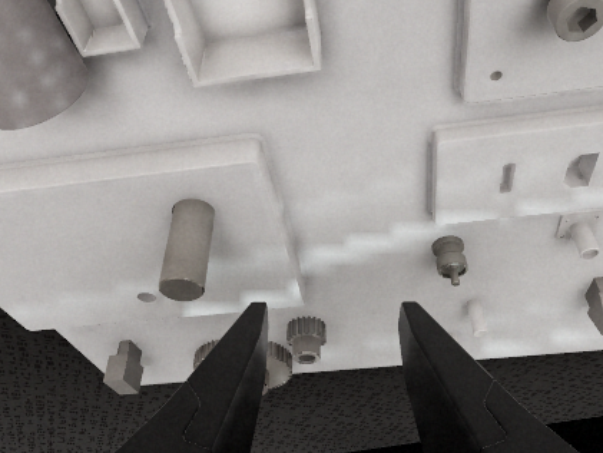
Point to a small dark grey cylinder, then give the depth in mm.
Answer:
(449, 261), 239 mm

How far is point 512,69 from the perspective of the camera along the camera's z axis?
0.166 metres

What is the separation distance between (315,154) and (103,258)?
0.106 m

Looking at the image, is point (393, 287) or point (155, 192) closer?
point (155, 192)

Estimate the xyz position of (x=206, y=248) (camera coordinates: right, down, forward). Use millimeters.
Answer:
(-35, 8, 198)

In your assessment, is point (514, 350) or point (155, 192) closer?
point (155, 192)

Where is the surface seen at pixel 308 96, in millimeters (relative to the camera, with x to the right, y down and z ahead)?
(3, -45, 184)

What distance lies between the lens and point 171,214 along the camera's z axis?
21.4 centimetres

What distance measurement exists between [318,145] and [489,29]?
0.242ft

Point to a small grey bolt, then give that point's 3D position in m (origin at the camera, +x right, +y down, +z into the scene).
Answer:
(570, 17), at (0.070, -0.055, 0.136)

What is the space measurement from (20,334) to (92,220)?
167 millimetres

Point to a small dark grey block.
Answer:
[600,303]

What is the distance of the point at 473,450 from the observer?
0.093 m

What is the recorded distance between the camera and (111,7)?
0.158 meters

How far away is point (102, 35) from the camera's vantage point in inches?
6.32

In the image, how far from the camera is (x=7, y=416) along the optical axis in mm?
450

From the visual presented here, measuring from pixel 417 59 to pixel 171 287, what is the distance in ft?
0.375

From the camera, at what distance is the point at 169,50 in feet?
0.558

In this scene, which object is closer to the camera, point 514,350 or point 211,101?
point 211,101

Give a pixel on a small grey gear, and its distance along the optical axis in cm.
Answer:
(308, 337), 30.2 cm

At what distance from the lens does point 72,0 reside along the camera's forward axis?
15.2cm
